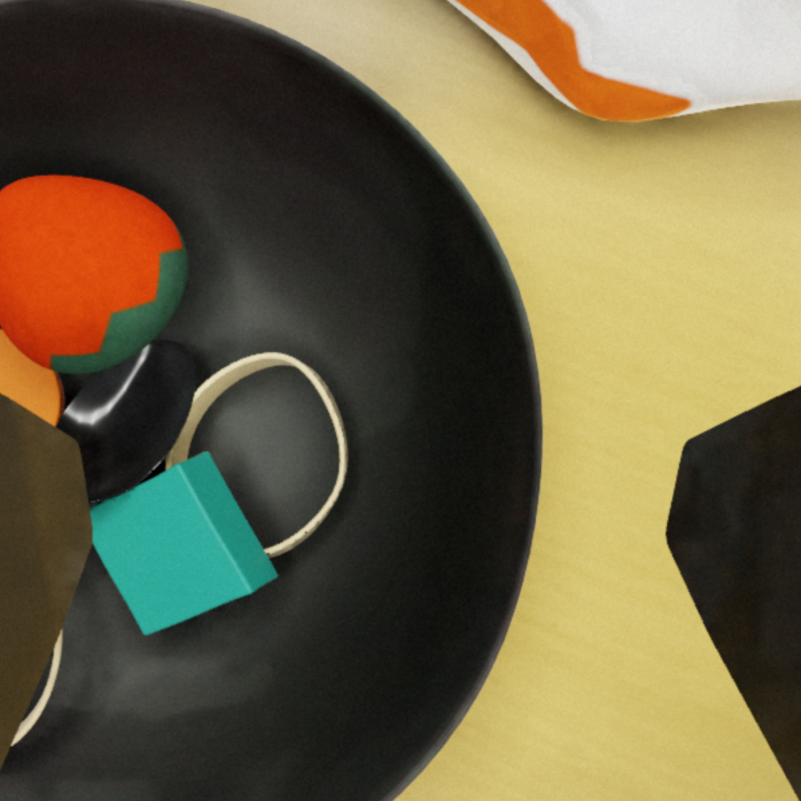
Specify the displacement of the fingertips to point (631, 50), resolved along the gripper's left-right, up-down and forward-back axes.
6.3 cm to the right; 1.2 cm up; 15.9 cm forward
Distance between end-effector fingertips and the red toy strawberry?
around 12.1 cm
Point (43, 407) — left of the gripper or not? Return a boolean.
true
What's the forward offset of the teal block from the fingertips along the tool axis?
around 9.3 cm
How far must the fingertips go to be at point (316, 201)?
around 13.8 cm
How far forward until the jaws are level with point (43, 407)?
around 12.0 cm
In which direction and by how much should the end effector translate sideways to align with the teal block?
3.9 cm to the left
which way in the cam pic up or down so the jaws face the teal block
down
